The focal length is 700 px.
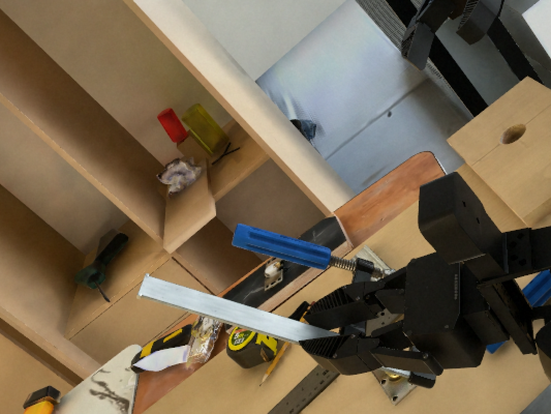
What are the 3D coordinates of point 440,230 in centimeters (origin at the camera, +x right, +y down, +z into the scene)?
(10.9, 1.5, 46.3)

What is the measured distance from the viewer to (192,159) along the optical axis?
6.591 ft

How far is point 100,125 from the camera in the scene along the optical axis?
2031 mm

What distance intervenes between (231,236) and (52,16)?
88.2 cm

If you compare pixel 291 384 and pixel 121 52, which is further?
pixel 121 52

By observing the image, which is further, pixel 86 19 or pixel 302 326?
pixel 86 19

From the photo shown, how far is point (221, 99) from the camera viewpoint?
5.369ft

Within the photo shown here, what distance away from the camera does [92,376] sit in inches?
54.17

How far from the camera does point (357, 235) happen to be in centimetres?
107.5

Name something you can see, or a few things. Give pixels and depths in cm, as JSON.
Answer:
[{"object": "clamp", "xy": [267, 322], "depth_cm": 62.8}, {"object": "yellow-green container", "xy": [218, 138], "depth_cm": 205.1}, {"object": "light wood panel", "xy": [542, 113], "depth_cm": 88.8}, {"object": "white paper slip", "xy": [161, 362], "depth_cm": 116.4}]

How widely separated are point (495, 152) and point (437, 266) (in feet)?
1.257

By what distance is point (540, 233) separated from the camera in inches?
19.85

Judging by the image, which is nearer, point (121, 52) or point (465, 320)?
point (465, 320)

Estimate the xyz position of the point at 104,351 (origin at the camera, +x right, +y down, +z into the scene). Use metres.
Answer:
(-0.493, 0.416, 2.013)

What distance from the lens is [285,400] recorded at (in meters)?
0.858

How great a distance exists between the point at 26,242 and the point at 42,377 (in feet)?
1.376

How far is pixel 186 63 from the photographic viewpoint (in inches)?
62.59

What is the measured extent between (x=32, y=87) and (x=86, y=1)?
345 millimetres
